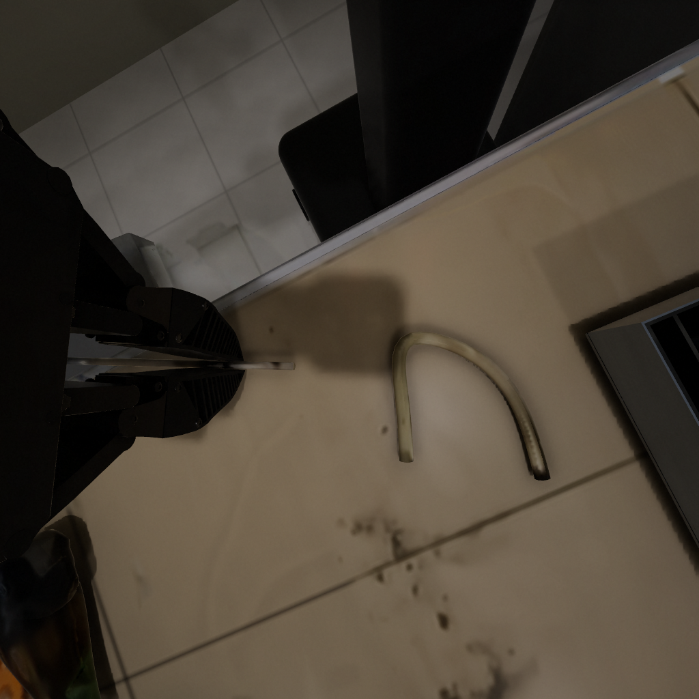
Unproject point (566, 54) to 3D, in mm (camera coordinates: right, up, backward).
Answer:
(378, 512, -570)

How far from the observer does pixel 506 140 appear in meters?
0.817

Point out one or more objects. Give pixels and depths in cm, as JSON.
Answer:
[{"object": "beige tube", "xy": [539, 457], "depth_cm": 15.3}, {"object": "long thin metal rod", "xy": [127, 362], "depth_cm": 18.4}]

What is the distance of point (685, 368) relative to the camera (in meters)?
0.132

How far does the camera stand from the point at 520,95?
0.701 metres

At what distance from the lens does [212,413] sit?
0.488 ft

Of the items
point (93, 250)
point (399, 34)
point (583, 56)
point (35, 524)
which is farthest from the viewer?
point (583, 56)

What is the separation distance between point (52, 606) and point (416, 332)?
0.224 m

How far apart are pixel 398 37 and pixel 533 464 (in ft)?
1.272

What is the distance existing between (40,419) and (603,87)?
82.5 cm

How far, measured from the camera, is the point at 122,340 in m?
0.110

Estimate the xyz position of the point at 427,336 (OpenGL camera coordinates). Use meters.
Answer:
(0.039, 0.007, -0.164)

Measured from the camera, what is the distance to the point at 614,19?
48.3 cm

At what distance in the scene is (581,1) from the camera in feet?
1.653

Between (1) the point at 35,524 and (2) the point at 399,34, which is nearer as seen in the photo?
(1) the point at 35,524

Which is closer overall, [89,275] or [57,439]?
[57,439]

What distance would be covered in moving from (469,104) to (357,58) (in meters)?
0.156

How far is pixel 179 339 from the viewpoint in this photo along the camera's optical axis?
12.4 cm
